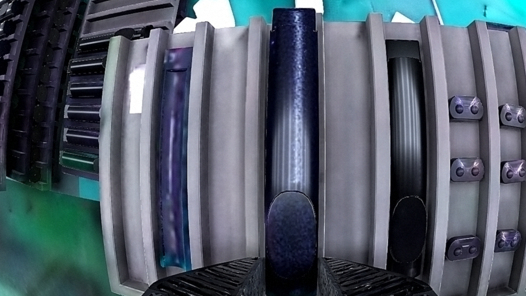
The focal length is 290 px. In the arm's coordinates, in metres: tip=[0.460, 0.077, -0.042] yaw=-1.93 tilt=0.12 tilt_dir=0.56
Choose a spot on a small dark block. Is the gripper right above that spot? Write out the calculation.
Small dark block: pixel (458, 103)
Spot straight below the gripper: (298, 243)
Error right in the image ≈ 0.088 m
Error up in the image ≈ 0.074 m
Image right, in the arm's axes = (cos(yaw), sin(yaw)) = (cos(-1.93), sin(-1.93)) = (-0.352, -0.936)
Image up, in the arm's axes = (-sin(yaw), cos(yaw)) = (0.936, -0.352)
Move = error right × image right + error up × image up = 0.088 × (-0.352, -0.936) + 0.074 × (0.936, -0.352) = (0.038, -0.108) m
Goal = tip + move = (0.460, 0.077) + (0.038, -0.108) = (0.498, -0.031) m
Distance to move = √(0.038² + (-0.108)²) = 0.114 m
Lined up (within 0.02 m)? 0.114 ≥ 0.02, so no
